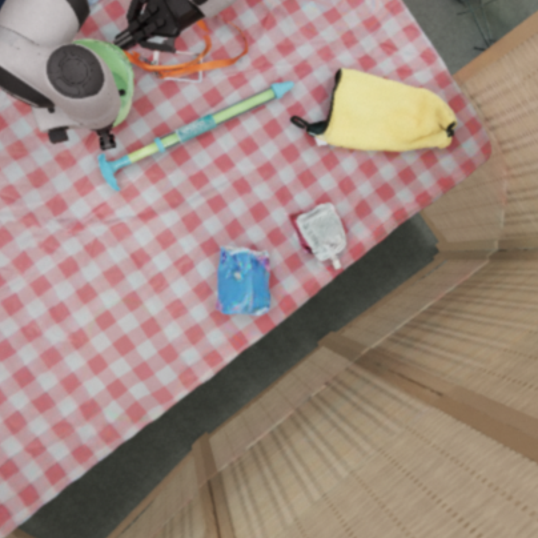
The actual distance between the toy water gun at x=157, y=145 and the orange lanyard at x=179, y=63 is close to 0.18 m.
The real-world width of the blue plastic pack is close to 0.10 m.
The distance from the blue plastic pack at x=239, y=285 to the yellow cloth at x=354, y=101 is 0.44 m.
